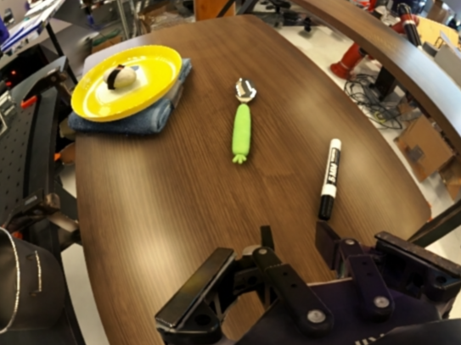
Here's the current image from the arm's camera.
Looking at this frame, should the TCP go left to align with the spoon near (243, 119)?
yep
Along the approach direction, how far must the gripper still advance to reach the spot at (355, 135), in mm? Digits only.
164
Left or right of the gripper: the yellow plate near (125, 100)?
left
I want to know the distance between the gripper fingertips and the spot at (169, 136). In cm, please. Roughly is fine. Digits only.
21
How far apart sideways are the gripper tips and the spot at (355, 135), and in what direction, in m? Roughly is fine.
0.13 to the right
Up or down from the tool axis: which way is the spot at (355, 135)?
up
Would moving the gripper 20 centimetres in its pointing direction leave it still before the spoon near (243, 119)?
nope
